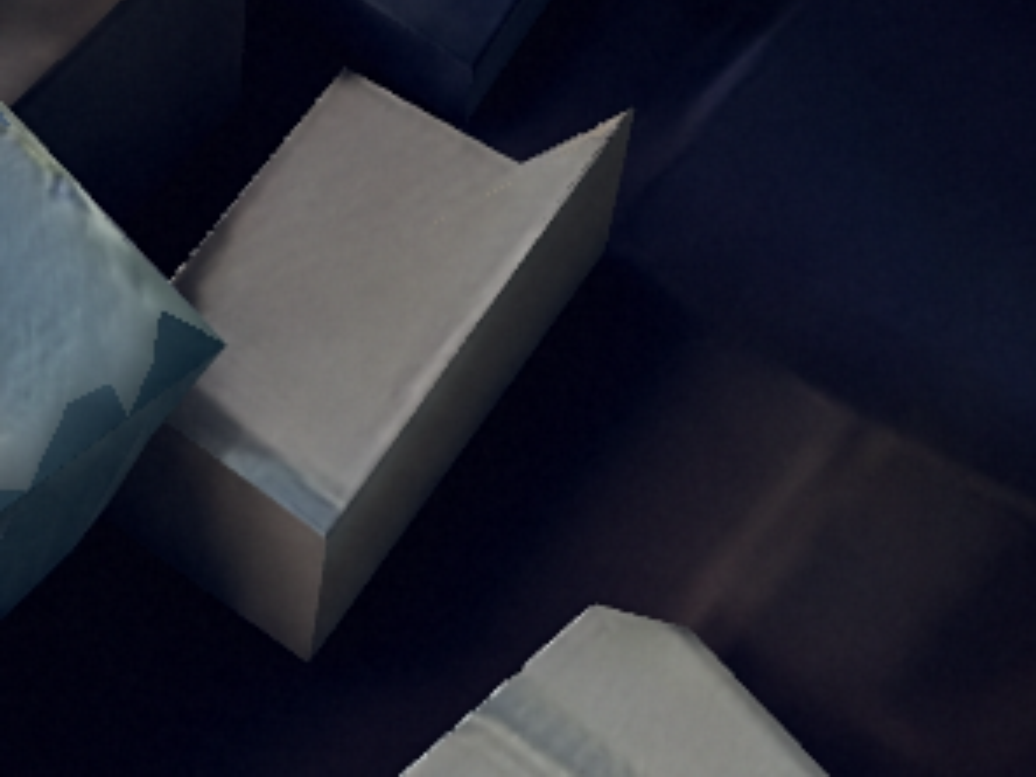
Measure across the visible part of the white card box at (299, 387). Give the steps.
True size: about 8.4 cm
Edges: (172, 566), (477, 140)
Size in pixels = sqrt((477 - 172)^2 + (566 - 140)^2) = 524 px
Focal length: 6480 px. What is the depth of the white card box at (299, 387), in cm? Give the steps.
Distance = focal length * true size / size in pixels = 6480 * 8.4 / 524 = 103.9 cm
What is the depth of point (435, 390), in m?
1.011
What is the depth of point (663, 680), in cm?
100.9
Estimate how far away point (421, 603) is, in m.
1.044
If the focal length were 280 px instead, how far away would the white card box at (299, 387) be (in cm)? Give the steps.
Distance = focal length * true size / size in pixels = 280 * 8.4 / 524 = 4.5 cm
